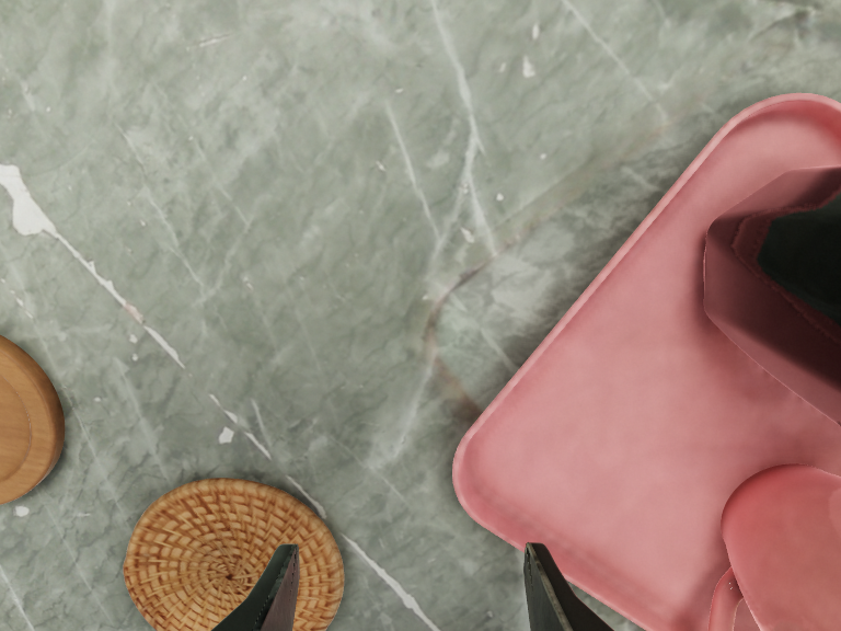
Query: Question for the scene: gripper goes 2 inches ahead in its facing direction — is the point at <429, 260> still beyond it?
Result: Yes
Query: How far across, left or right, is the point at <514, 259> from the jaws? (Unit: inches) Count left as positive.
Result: -1.7
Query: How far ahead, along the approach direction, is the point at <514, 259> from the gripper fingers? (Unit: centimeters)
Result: 8.8
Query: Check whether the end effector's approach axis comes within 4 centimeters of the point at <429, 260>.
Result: No
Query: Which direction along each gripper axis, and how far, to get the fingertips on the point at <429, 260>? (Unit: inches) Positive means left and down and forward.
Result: [-0.3, -3.7, 3.5]
